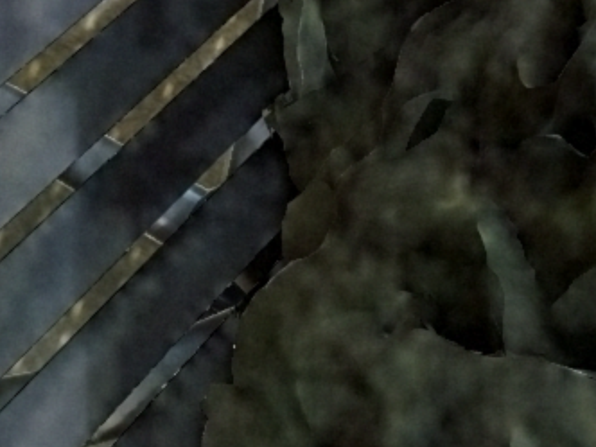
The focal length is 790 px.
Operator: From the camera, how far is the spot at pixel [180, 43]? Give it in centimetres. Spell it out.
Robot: Twenty centimetres.
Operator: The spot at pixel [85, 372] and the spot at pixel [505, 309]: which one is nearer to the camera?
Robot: The spot at pixel [505, 309].
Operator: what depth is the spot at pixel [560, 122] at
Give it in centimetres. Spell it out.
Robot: Fourteen centimetres.
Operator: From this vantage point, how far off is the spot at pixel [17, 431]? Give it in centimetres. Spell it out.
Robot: Eighteen centimetres.
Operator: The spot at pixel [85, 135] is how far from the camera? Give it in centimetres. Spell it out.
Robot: Nineteen centimetres.
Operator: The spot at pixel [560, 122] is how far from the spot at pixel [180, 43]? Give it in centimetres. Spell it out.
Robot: Eleven centimetres.
